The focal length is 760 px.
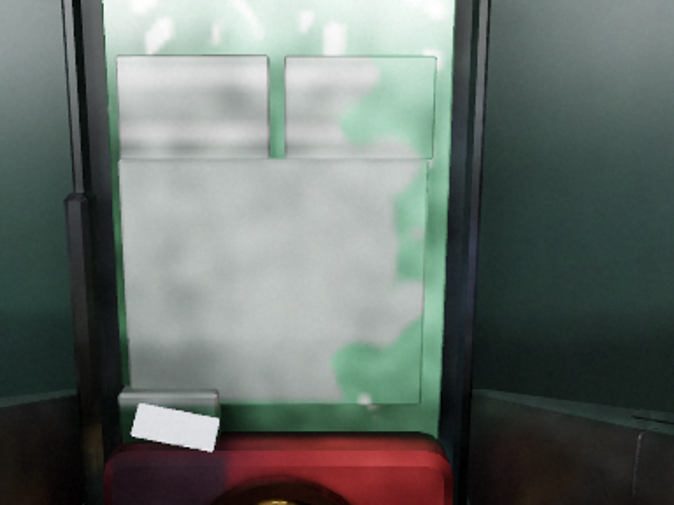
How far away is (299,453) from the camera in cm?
10.2

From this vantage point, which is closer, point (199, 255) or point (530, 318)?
point (199, 255)

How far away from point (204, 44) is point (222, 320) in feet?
0.12

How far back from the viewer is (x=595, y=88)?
0.14 metres

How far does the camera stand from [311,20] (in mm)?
96

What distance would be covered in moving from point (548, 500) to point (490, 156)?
0.255 feet

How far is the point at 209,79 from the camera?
0.315 feet

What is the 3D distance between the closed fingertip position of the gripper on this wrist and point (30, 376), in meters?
0.06

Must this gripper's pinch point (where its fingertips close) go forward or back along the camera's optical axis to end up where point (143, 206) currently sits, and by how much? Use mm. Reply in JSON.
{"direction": "back", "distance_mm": 20}

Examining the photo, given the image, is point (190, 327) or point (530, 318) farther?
point (530, 318)

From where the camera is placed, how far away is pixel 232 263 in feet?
0.33

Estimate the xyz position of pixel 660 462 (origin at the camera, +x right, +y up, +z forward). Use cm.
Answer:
(2.6, -1.7, 6.3)

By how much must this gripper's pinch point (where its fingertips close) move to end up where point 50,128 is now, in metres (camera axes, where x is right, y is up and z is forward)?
(-0.047, 0.048, 0.022)

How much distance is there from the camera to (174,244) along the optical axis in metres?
0.10

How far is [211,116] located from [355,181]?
0.067ft

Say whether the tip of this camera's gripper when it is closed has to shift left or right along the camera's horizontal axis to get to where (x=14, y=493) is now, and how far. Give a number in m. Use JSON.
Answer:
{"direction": "left", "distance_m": 0.030}

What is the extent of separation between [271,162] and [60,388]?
81mm

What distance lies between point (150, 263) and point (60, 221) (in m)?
0.05

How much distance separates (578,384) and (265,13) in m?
0.10

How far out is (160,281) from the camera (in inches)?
3.97

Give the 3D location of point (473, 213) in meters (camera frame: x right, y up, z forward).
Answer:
(0.018, 0.005, 0.102)

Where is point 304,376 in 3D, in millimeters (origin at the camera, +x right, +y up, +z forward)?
(-4, -17, 104)

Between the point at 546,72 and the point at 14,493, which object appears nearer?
the point at 14,493

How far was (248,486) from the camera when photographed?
0.10 metres

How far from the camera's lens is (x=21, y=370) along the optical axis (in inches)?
5.90
